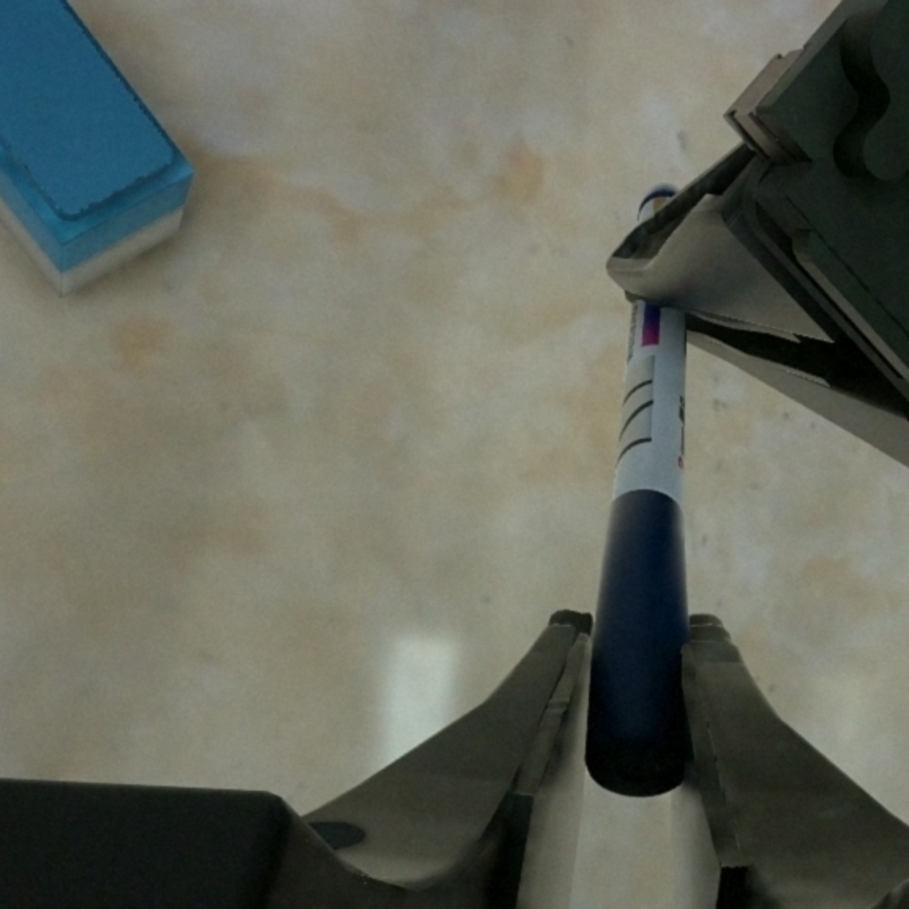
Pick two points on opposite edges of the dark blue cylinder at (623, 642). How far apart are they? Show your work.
True size ≈ 1.1 cm
Edges: (591, 641), (683, 644)
Size in pixels = √((683 - 591)² + (644 - 641)²) = 92 px
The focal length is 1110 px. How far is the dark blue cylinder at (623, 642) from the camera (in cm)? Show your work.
Depth = focal length · true size / size in pixels = 1110 · 1.1 / 92 = 13.3 cm
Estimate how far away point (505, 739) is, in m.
0.099
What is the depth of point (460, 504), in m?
0.288
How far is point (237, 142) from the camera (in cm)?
27.9
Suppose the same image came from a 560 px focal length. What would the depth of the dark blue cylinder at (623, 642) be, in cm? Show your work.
Depth = focal length · true size / size in pixels = 560 · 1.1 / 92 = 6.7 cm
